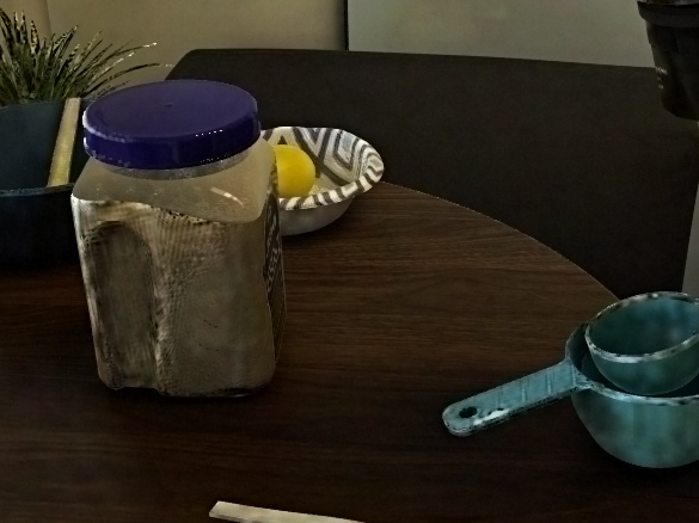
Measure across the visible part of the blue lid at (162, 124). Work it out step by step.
Actual size ≈ 9.1 cm
Edges: (83, 124), (260, 124)
Size in pixels = 260 − 83 = 177 px
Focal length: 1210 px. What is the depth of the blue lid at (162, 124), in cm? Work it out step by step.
Depth = focal length × actual size ÷ size in pixels = 1210 × 9.1 ÷ 177 = 62.2 cm
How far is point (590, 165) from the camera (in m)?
1.97
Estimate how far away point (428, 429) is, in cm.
65.3
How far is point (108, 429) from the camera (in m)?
0.66
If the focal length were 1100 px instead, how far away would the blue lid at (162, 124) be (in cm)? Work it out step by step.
Depth = focal length × actual size ÷ size in pixels = 1100 × 9.1 ÷ 177 = 56.6 cm
